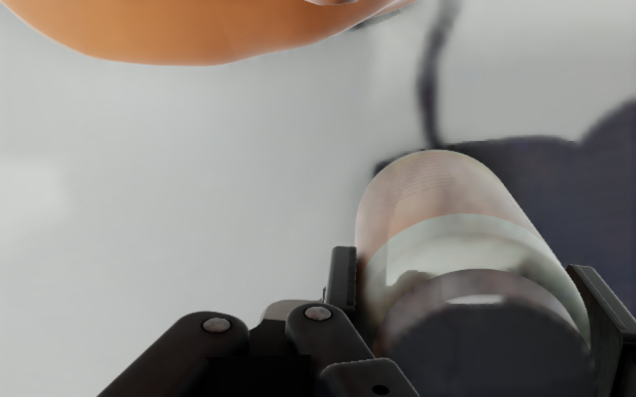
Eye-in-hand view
I want to know how far the bottle at x=462, y=223 is from the camera. (in centimeters)
~13.3cm
Please tell me the depth of pixel x=167, y=9 as seen from the camera. (in centimeters)
~13.1cm
depth of pixel x=193, y=348
(in centimeters)
~10.6cm
Camera-to-pixel x=94, y=107 range in centimeters?
~20.6cm
Answer this for the image: pixel x=131, y=391 closer to the camera than pixel x=400, y=171?
yep
